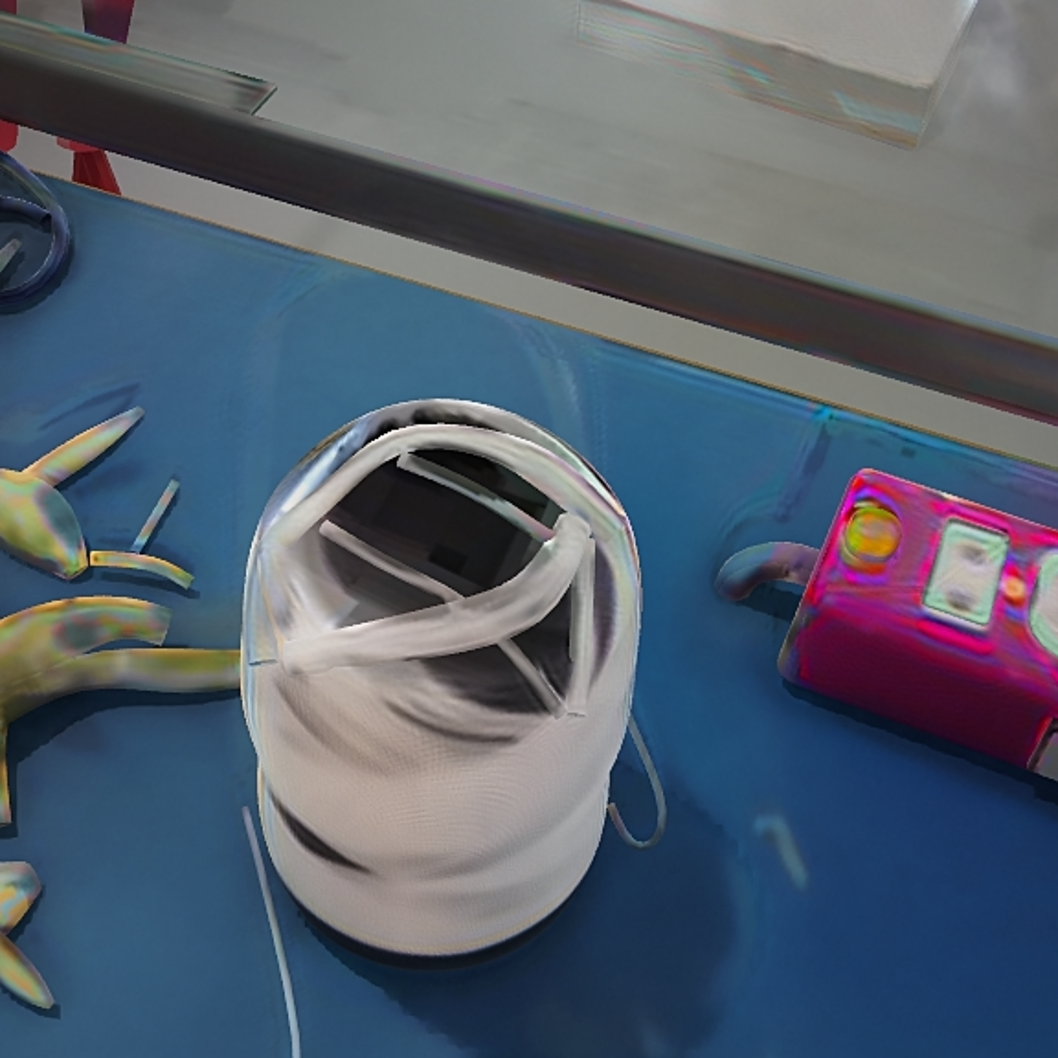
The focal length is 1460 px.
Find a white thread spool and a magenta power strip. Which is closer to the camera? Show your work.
White thread spool: at (405, 834), depth ≈ 26.2 cm
Magenta power strip: at (967, 634), depth ≈ 33.4 cm
Depths: 26.2 < 33.4
Answer: white thread spool
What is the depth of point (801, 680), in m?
0.355
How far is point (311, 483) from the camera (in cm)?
26.9
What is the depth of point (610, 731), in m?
0.271
